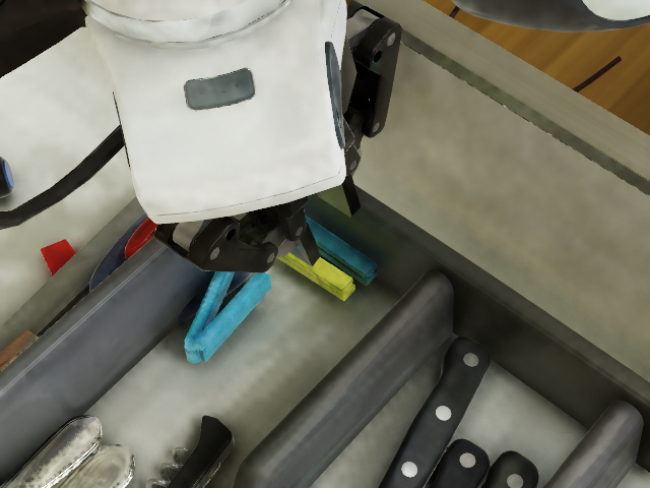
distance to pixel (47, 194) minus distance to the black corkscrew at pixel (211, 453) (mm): -162
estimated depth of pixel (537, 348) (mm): 562
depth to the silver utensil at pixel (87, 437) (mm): 567
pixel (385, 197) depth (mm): 633
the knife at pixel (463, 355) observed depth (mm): 578
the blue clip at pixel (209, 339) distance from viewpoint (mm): 583
